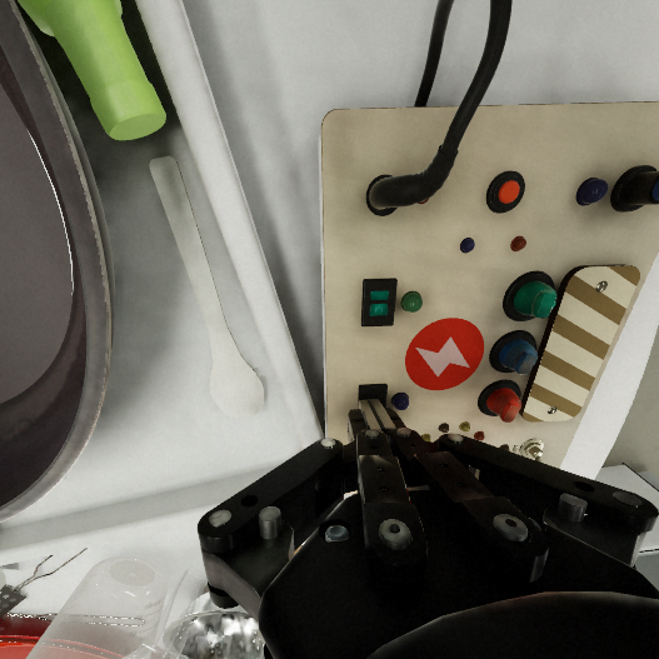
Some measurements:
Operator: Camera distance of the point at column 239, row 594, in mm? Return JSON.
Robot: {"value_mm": 65}
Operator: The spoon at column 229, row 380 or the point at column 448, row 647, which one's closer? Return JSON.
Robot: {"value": "point at column 448, row 647"}
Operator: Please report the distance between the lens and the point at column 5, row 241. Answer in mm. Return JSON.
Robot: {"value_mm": 149}
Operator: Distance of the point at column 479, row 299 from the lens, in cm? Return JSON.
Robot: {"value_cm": 15}
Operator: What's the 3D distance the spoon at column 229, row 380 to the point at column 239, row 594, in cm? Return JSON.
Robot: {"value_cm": 12}
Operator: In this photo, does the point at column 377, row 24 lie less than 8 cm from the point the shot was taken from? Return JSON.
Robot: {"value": false}
